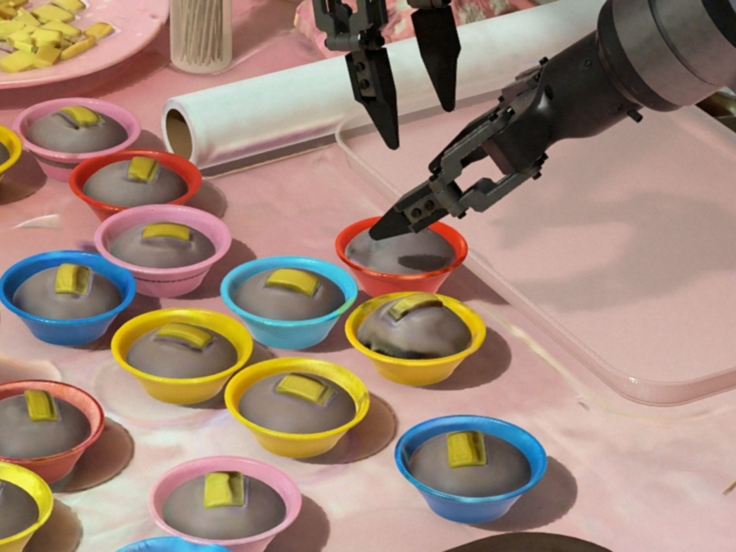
Question: Of the red container at 3,422 and the point at 216,144, which lies nearer to the camera?
Answer: red container at 3,422

Question: Find the distance between the pink container at 129,123 and the camera. Use metres. Just the number.
Answer: 1.79

Question: Which is nearest the camera out of the point at 403,458 and the point at 10,25?
Answer: point at 403,458

Question: Along the viewing direction, how far away is the point at 372,44, in metres? Just the number.
Answer: 1.57

Question: i need the depth for the point at 276,499
Use metres. Just the number.
Answer: 1.45

